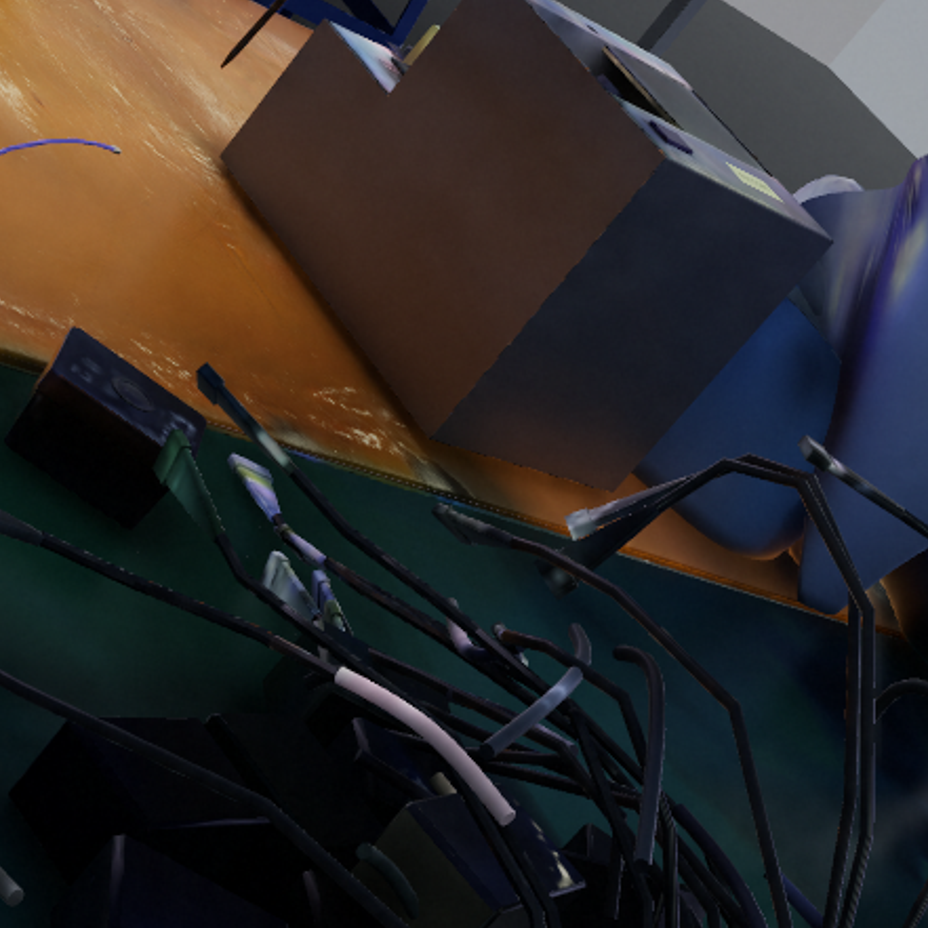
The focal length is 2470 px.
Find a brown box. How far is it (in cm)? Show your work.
Location: (510, 243)
Endpoints: (307, 37), (704, 388)
Span in the image = √((704 − 307)² + (388 − 37)²) = 530 px
Physical span ≈ 22.6 cm
Distance = focal length × physical span / span in the image = 2470 × 22.6 / 530 = 105.3 cm
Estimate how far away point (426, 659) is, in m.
0.845
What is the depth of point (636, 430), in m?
1.059
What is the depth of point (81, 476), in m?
0.761
